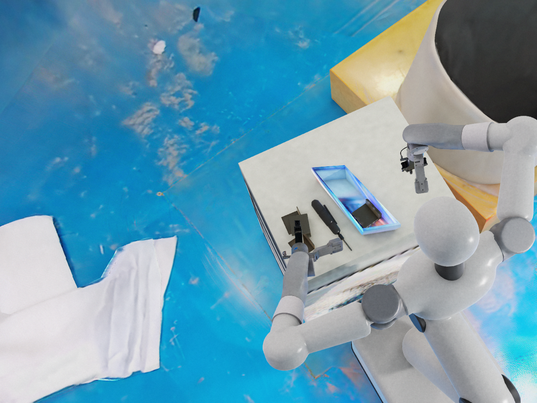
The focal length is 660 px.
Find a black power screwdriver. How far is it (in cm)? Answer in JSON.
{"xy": [326, 215], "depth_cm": 248.2}
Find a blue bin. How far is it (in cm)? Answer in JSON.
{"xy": [350, 191], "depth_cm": 254.5}
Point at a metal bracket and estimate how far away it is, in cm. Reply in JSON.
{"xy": [366, 212], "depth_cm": 249.0}
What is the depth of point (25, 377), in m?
3.151
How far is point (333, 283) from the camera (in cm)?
255.2
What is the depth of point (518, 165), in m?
1.907
